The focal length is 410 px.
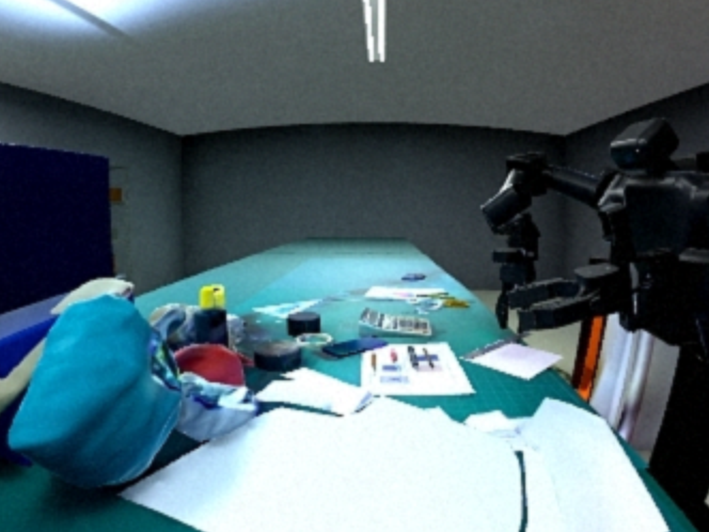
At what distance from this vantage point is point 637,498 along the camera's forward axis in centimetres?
36.1

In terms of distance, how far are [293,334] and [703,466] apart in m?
1.185

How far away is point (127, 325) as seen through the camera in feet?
1.515

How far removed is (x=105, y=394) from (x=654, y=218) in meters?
0.982

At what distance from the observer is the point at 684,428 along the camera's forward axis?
73.5 centimetres

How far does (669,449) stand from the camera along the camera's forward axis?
77.4cm

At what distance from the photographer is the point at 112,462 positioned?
36.1cm

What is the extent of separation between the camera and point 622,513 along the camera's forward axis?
0.341 metres

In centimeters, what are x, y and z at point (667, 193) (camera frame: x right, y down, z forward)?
(61.3, -16.0, 63.6)

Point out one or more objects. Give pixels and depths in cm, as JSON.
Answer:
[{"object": "white paper sheet", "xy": [507, 355], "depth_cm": 90.4}, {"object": "beige desk calculator", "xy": [421, 327], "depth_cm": 109.5}, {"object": "white printed sheet", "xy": [387, 385], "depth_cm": 74.8}, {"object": "large loose white sheet", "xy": [577, 507], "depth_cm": 36.8}, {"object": "teal blue cloth", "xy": [86, 400], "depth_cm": 35.4}]

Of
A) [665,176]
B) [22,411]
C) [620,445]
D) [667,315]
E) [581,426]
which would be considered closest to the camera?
[22,411]

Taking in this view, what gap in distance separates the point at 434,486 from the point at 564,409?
0.328 meters

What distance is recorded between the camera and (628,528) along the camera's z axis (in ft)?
1.032

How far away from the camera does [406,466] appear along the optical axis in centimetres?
47.9

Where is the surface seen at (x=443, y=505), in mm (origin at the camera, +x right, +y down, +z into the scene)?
(103, 268, 400)

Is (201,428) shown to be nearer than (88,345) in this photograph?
No

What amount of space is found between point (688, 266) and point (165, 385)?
711 mm

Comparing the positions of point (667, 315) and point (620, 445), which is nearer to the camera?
point (667, 315)
